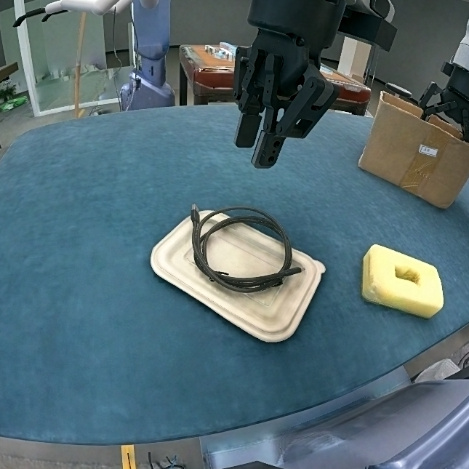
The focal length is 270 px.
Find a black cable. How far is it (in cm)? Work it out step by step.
Pixel: (201, 259)
Opposite edges: (192, 247), (291, 250)
Size in pixels = sqrt((291 - 192)^2 + (250 - 247)^2) = 99 px
Physical size: about 11.4 cm
Distance = focal length * physical size / size in pixels = 270 * 11.4 / 99 = 31.1 cm
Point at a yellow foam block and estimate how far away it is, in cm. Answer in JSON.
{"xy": [406, 288], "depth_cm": 26.6}
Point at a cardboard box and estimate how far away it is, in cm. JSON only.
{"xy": [411, 144], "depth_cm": 40.5}
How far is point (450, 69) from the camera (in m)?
0.316
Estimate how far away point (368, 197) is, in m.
0.436
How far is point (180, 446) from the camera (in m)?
0.720
